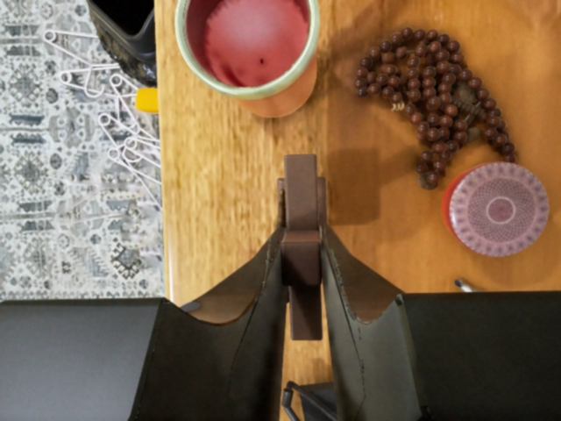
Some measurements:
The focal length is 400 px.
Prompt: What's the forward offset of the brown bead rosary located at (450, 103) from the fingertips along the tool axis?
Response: 160 mm

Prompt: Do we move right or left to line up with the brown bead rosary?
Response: right

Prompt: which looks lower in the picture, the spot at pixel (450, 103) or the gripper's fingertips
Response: the gripper's fingertips

